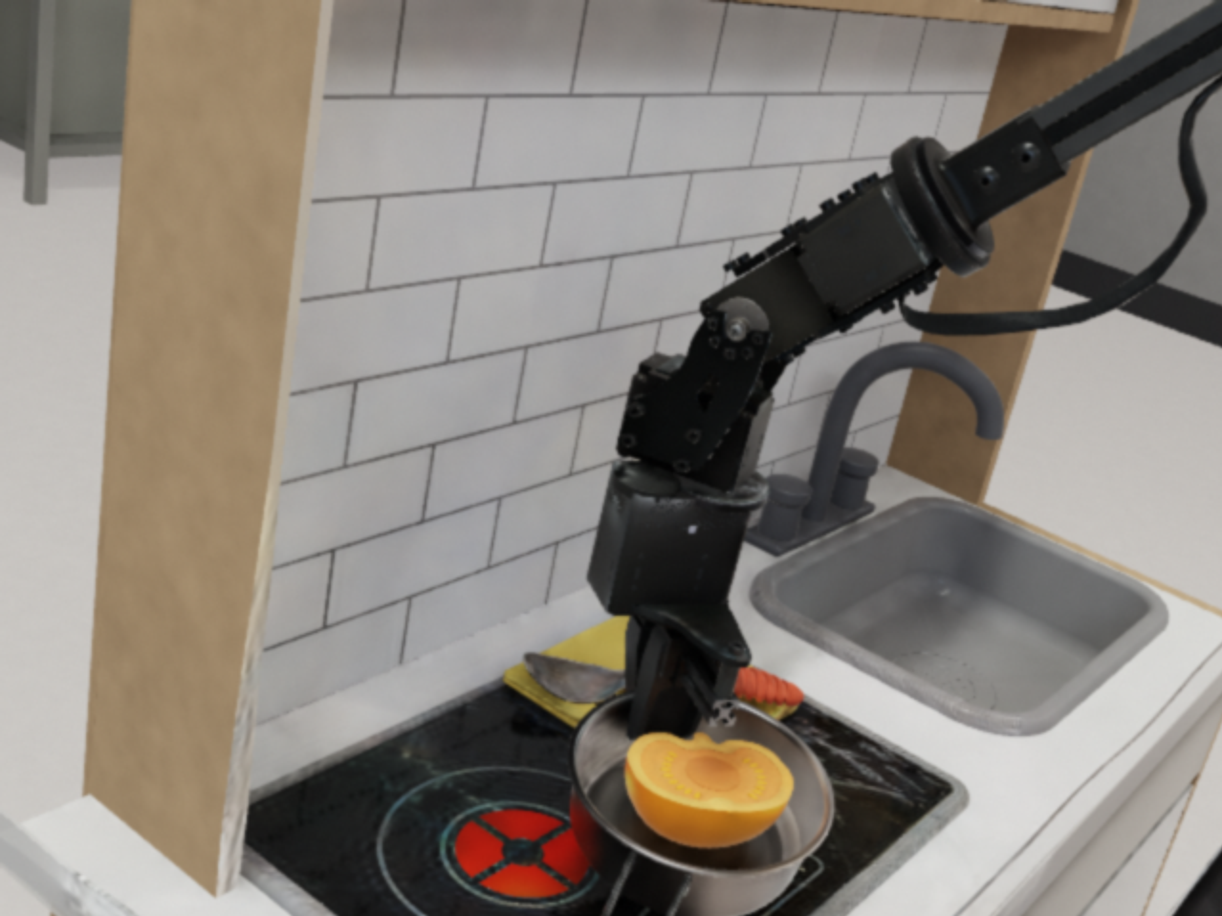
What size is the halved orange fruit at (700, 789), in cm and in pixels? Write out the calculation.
True size ≈ 6.0 cm
Opposite edges: (627, 789), (793, 789)
Size in pixels = 793 − 627 = 166 px
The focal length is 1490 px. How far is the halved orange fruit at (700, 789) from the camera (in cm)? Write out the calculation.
Distance = focal length × true size ÷ size in pixels = 1490 × 6.0 ÷ 166 = 53.9 cm
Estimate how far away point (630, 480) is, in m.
0.51
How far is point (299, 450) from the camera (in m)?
0.56
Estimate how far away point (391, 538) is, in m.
0.63
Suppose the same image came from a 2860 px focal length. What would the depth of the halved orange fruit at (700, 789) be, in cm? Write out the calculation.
Distance = focal length × true size ÷ size in pixels = 2860 × 6.0 ÷ 166 = 103.4 cm
